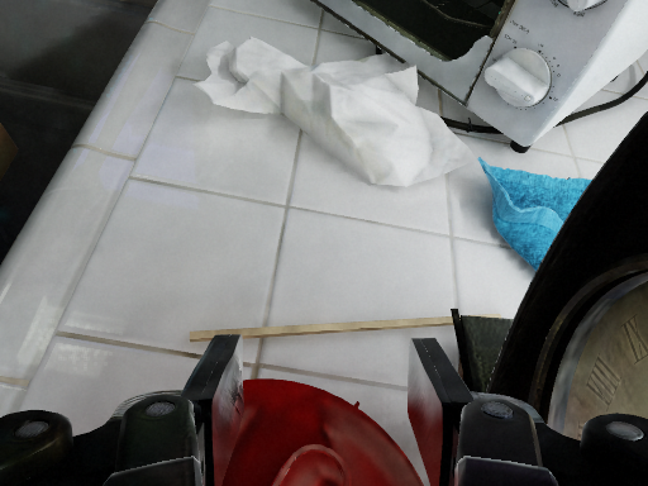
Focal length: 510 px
1. Of the white crumpled paper towel located at (410, 143) and the thin wooden skewer located at (287, 329), which one is farther from the camera?
A. the thin wooden skewer
B. the white crumpled paper towel
B
2. What's the range from the camera to the point at (149, 155)?
A. 340 millimeters
B. 611 millimeters
A
3. Looking at this photo, would you say the point at (280, 280) is nearer to the camera than the point at (596, 365)?
A. Yes
B. No
B
4. Quick one: depth of the point at (44, 38)?
A. 596 millimeters
B. 312 millimeters
A
5. Find the distance between the point at (385, 481) and the camera.
A. 185 millimeters
B. 89 millimeters
A
6. Which is nearer to the camera, would you say: the point at (503, 52) or the point at (70, 434)?
A. the point at (70, 434)
B. the point at (503, 52)
A
7. distance the white crumpled paper towel located at (410, 143) and the point at (70, 434)
A. 109 millimeters
B. 556 millimeters
C. 323 millimeters
D. 188 millimeters
C
